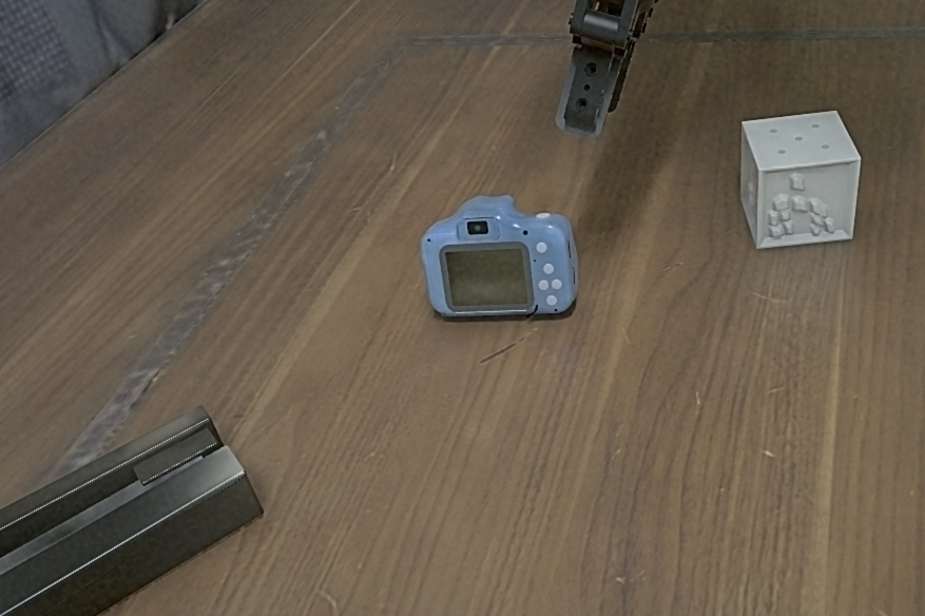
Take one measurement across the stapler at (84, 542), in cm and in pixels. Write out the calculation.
Physical span ≈ 6.3 cm
Endpoints: (48, 483), (120, 601)
Apparent span = √((120 - 48)² + (601 - 483)²) = 138 px
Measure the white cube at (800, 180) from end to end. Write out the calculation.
Physical span ≈ 7.3 cm
Endpoints: (794, 116), (807, 243)
Apparent span = √((807 - 794)² + (243 - 116)²) = 128 px
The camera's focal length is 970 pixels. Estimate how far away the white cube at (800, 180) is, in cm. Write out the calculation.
Distance from the camera = focal length · physical span / apparent span = 970 · 7.3 / 128 = 55.3 cm
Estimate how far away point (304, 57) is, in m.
0.84
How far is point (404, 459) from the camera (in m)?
0.46
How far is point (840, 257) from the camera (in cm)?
53.1
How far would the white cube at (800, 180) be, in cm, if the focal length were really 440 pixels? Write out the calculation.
Distance from the camera = focal length · physical span / apparent span = 440 · 7.3 / 128 = 25.1 cm
